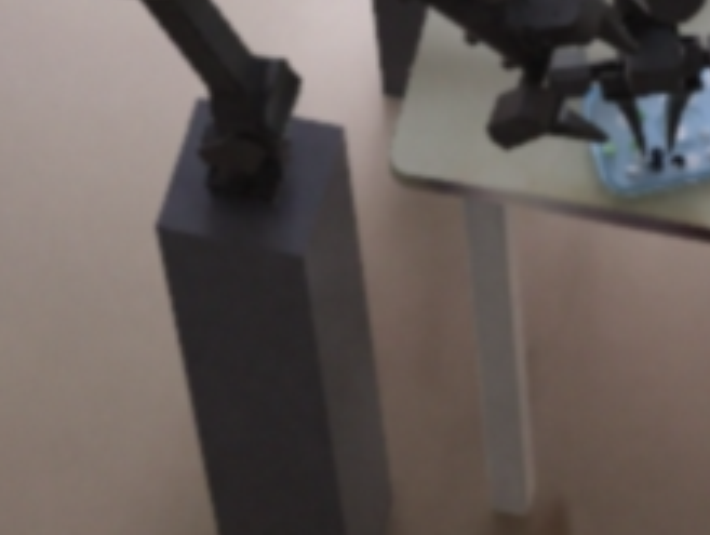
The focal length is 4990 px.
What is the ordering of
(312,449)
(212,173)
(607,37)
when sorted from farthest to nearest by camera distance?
(312,449), (212,173), (607,37)

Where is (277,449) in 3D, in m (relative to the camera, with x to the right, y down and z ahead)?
(-0.076, 0.177, 4.870)

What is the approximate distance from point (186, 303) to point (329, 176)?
0.669 feet

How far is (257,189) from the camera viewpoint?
4.51 m

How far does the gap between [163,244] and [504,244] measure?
1.143 ft

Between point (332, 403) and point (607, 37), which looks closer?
point (607, 37)

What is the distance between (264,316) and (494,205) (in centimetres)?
23.8

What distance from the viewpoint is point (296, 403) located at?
4771 millimetres

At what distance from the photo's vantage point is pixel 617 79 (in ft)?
14.56

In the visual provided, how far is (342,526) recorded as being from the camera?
16.363 ft

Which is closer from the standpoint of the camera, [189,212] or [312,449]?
[189,212]

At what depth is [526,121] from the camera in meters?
4.13

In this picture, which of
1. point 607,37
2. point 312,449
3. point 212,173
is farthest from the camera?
point 312,449

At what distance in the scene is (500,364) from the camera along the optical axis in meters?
4.92

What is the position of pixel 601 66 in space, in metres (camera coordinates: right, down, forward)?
(0.220, -0.179, 4.450)

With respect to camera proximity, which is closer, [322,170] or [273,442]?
[322,170]

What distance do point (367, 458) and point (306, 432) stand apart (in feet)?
0.74

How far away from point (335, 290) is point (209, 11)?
449 millimetres

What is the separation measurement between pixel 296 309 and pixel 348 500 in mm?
428

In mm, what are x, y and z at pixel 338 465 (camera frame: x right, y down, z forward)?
(-16, 194, 4885)

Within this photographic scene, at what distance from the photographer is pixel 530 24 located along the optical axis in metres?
4.14

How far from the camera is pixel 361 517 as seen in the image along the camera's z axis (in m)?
5.07

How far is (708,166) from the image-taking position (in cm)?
451.2
